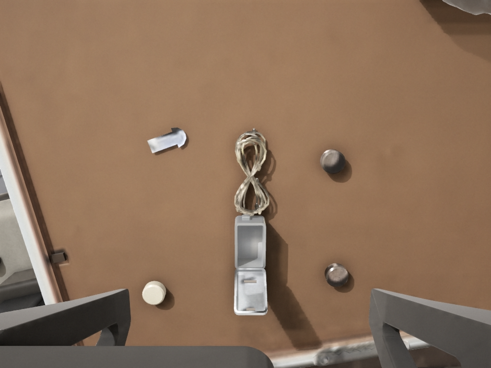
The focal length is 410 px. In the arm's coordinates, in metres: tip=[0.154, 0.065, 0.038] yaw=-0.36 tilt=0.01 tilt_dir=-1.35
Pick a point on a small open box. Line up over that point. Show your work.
Small open box: at (246, 285)
Spot straight below the gripper: (247, 244)
Error right in the image ≈ 0.000 m
Error up in the image ≈ -0.014 m
Image right, in the arm's axes = (cos(yaw), sin(yaw)) = (cos(-0.36), sin(-0.36)) = (0.936, -0.352)
Image up, in the arm's axes = (-sin(yaw), cos(yaw)) = (0.352, 0.936)
Move = error right × image right + error up × image up = 0.000 × (0.936, -0.352) + (-0.014) × (0.352, 0.936) = (-0.005, -0.013) m
New position = tip + move = (0.154, 0.065) + (-0.005, -0.013) = (0.149, 0.052) m
Distance to move = √((-0.005)² + (-0.013)²) = 0.014 m
Lined up before moving (within 0.02 m)? 0.014 < 0.02, so yes
